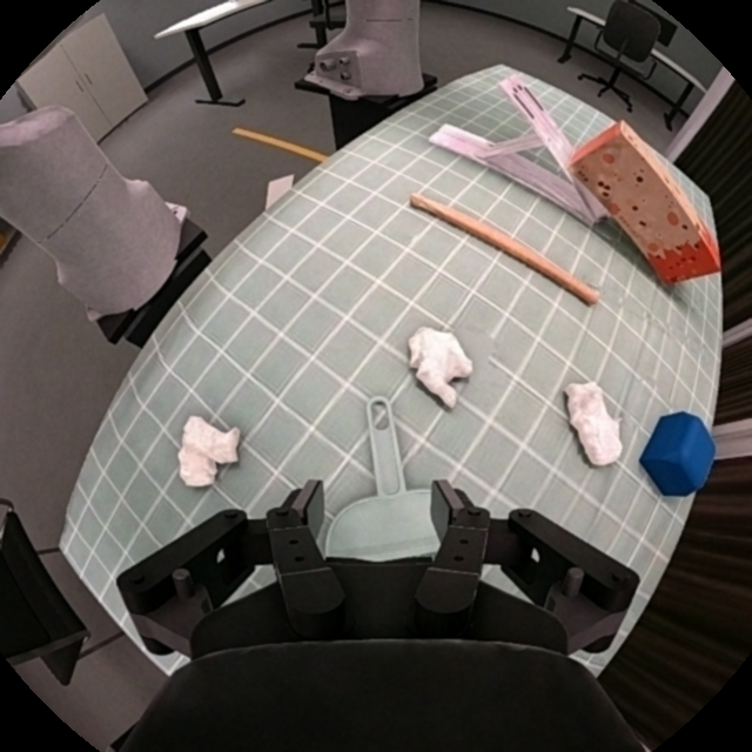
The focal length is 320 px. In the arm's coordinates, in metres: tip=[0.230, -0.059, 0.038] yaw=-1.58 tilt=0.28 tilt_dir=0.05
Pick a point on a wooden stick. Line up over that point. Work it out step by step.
Wooden stick: at (511, 243)
Where the gripper would land: (379, 485)
Gap right in the image ≈ 0.137 m
Gap up in the image ≈ 0.226 m
Image right, in the arm's axes = (cos(yaw), sin(yaw)) = (cos(-1.58), sin(-1.58)) = (-0.009, -1.000)
Image up, in the arm's axes = (-sin(yaw), cos(yaw)) = (1.000, -0.009)
Move = gap right * image right + gap up * image up = 0.137 * (-0.009, -1.000) + 0.226 * (1.000, -0.009) = (0.225, -0.139) m
New position = tip + move = (0.230, -0.059) + (0.225, -0.139) = (0.455, -0.198) m
Distance to move = sqrt(0.225^2 + (-0.139)^2) = 0.264 m
Lined up before the move (within 0.02 m)? 0.264 >= 0.02, so no
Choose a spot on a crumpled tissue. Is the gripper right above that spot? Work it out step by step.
Crumpled tissue: at (199, 455)
Where the gripper would land: (379, 485)
Gap right in the image ≈ -0.150 m
Gap up in the image ≈ 0.018 m
Image right, in the arm's axes = (cos(yaw), sin(yaw)) = (cos(-1.58), sin(-1.58)) = (-0.009, -1.000)
Image up, in the arm's axes = (-sin(yaw), cos(yaw)) = (1.000, -0.009)
Move = gap right * image right + gap up * image up = -0.150 * (-0.009, -1.000) + 0.018 * (1.000, -0.009) = (0.019, 0.150) m
New position = tip + move = (0.230, -0.059) + (0.019, 0.150) = (0.249, 0.091) m
Distance to move = sqrt(0.019^2 + 0.150^2) = 0.151 m
Lined up (within 0.02 m)? 0.151 >= 0.02, so no
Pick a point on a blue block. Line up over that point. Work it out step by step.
Blue block: at (678, 438)
Where the gripper would land: (379, 485)
Gap right in the image ≈ 0.285 m
Gap up in the image ≈ 0.016 m
Image right, in the arm's axes = (cos(yaw), sin(yaw)) = (cos(-1.58), sin(-1.58)) = (-0.009, -1.000)
Image up, in the arm's axes = (-sin(yaw), cos(yaw)) = (1.000, -0.009)
Move = gap right * image right + gap up * image up = 0.285 * (-0.009, -1.000) + 0.016 * (1.000, -0.009) = (0.013, -0.285) m
New position = tip + move = (0.230, -0.059) + (0.013, -0.285) = (0.243, -0.344) m
Distance to move = sqrt(0.013^2 + (-0.285)^2) = 0.285 m
Lined up before the move (within 0.02 m)? 0.285 >= 0.02, so no
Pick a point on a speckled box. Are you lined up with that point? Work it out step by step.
Speckled box: at (670, 229)
Where the gripper would land: (379, 485)
Gap right in the image ≈ 0.341 m
Gap up in the image ≈ 0.244 m
Image right, in the arm's axes = (cos(yaw), sin(yaw)) = (cos(-1.58), sin(-1.58)) = (-0.009, -1.000)
Image up, in the arm's axes = (-sin(yaw), cos(yaw)) = (1.000, -0.009)
Move = gap right * image right + gap up * image up = 0.341 * (-0.009, -1.000) + 0.244 * (1.000, -0.009) = (0.241, -0.343) m
New position = tip + move = (0.230, -0.059) + (0.241, -0.343) = (0.471, -0.402) m
Distance to move = sqrt(0.241^2 + (-0.343)^2) = 0.419 m
Lined up (within 0.02 m)? 0.419 >= 0.02, so no
